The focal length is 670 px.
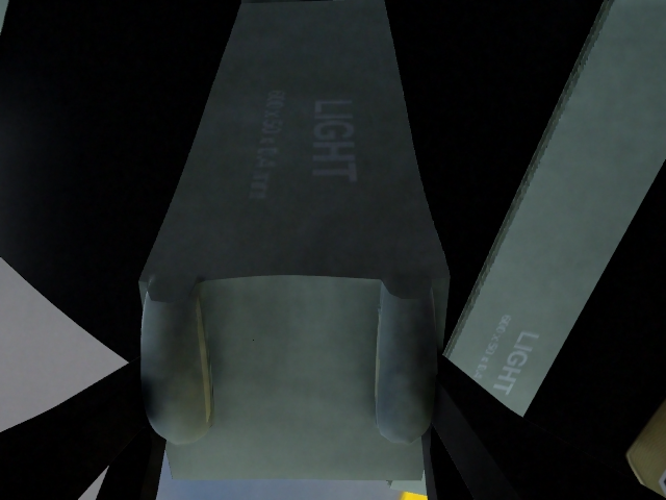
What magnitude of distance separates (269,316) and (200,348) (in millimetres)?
14

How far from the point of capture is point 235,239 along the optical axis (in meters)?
0.123

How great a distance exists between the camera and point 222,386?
0.125 meters

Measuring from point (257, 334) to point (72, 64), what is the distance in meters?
0.191

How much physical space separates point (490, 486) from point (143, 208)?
24.3 centimetres

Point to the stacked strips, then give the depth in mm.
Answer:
(534,169), 282 mm

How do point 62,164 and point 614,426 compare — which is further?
point 614,426

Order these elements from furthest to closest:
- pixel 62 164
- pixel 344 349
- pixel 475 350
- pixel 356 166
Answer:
1. pixel 475 350
2. pixel 62 164
3. pixel 356 166
4. pixel 344 349

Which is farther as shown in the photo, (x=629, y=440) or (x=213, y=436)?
(x=629, y=440)

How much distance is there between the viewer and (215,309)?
11.7 cm

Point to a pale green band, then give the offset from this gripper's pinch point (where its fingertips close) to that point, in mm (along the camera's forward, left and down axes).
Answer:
(324, 381), offset (-3, -6, 0)

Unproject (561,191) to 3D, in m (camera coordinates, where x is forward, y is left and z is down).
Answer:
(0.284, -0.097, -0.025)

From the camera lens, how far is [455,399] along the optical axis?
97mm

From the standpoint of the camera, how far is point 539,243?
0.970ft

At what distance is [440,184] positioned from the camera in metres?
0.291

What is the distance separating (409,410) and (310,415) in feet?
0.089

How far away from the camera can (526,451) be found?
0.079 metres

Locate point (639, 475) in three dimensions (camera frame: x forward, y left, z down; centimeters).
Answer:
(35.0, -16.1, 11.9)

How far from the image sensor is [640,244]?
1.007 ft
